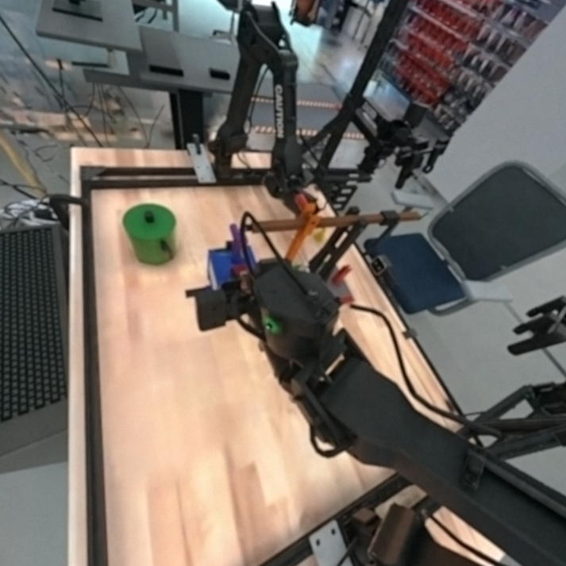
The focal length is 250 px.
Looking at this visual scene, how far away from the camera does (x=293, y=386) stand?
21.9 centimetres

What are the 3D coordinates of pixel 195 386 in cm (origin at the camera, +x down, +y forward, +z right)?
(20.1, 47.6, -17.5)

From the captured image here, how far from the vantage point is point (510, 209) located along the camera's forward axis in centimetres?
129.2

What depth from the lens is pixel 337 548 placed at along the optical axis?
1.322 feet

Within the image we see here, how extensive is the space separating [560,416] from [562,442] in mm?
77

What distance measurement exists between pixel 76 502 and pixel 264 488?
0.926 ft

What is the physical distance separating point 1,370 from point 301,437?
67.1cm

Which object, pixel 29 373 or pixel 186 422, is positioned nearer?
pixel 186 422

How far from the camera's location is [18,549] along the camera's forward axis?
2.644 ft

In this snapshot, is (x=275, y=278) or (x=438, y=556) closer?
(x=275, y=278)

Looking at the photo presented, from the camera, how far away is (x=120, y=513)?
362 mm

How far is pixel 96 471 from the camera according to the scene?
1.184 ft

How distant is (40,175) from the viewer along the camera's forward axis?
154.9 cm

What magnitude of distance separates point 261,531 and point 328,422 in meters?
0.351

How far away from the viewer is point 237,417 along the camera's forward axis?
1.550 ft

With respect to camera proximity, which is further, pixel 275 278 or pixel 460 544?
pixel 460 544

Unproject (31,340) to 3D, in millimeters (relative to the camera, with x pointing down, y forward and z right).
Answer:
(138, 565, -610)
